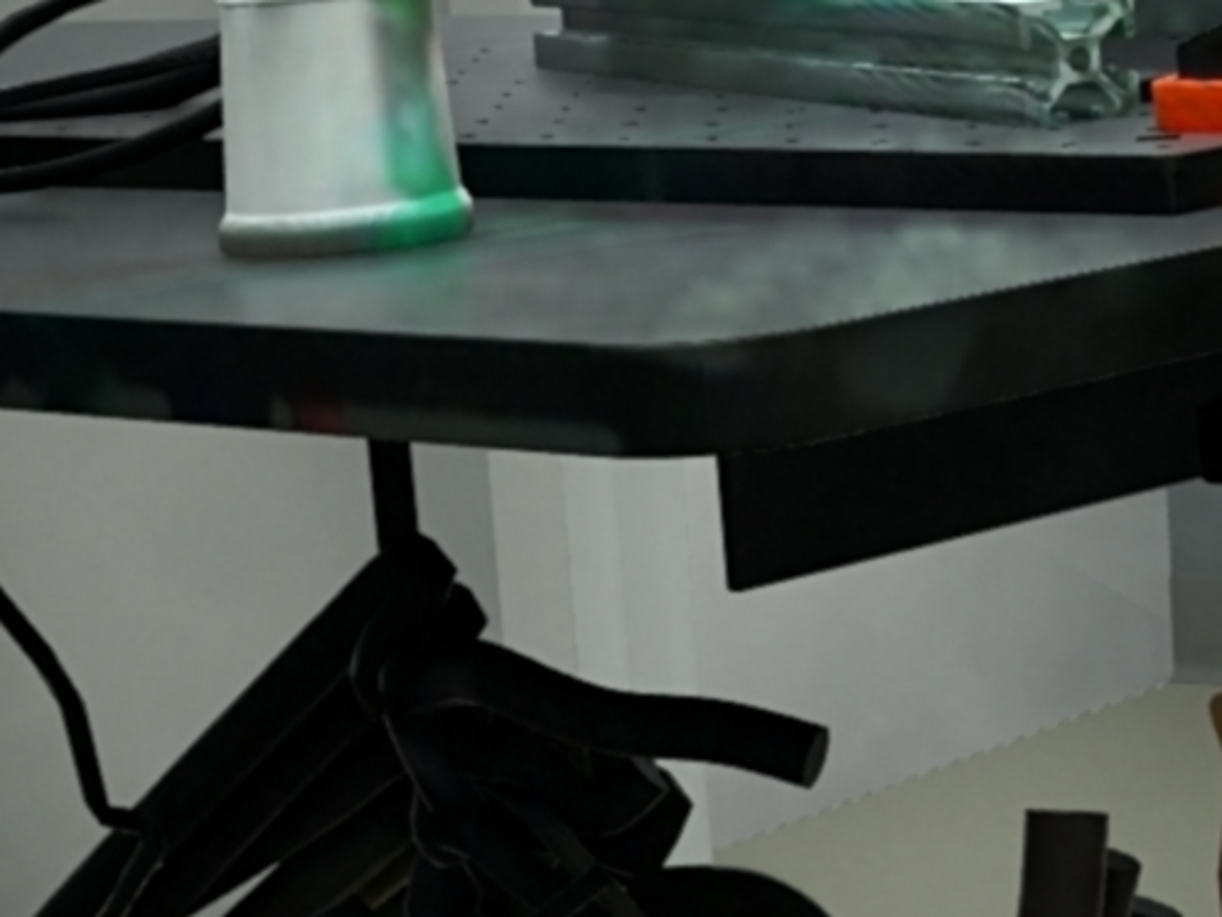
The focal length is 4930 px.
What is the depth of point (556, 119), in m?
1.105
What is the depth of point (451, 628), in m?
1.047
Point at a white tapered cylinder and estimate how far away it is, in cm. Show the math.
Position in the image: (303, 109)
Edges: (221, 64), (439, 45)
Size in the image = √((439 − 221)² + (64 − 45)²) = 219 px
Real size ≈ 4.3 cm
Distance from the camera = focal length × real size ÷ size in the image = 4930 × 4.3 ÷ 219 = 96.8 cm
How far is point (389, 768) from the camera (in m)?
1.088
